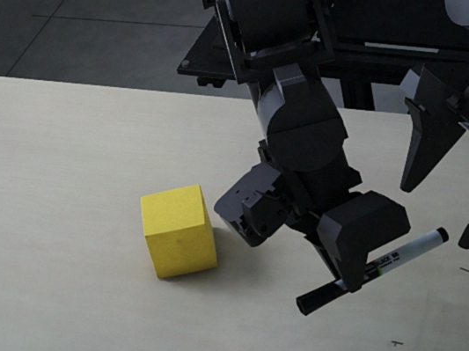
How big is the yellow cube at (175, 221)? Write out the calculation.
Physical span ~ 8.4 cm
Edge pixels: (169, 190), (187, 273)
Apparent span = sqrt((187 - 169)**2 + (273 - 190)**2) = 85 px
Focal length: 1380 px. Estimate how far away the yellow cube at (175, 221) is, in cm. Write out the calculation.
Depth = focal length * physical span / apparent span = 1380 * 8.4 / 85 = 136.4 cm
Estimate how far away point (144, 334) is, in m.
1.30
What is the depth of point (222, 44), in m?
1.54
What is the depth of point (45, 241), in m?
1.43
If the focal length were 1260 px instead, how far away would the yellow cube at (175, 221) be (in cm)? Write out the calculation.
Depth = focal length * physical span / apparent span = 1260 * 8.4 / 85 = 124.5 cm
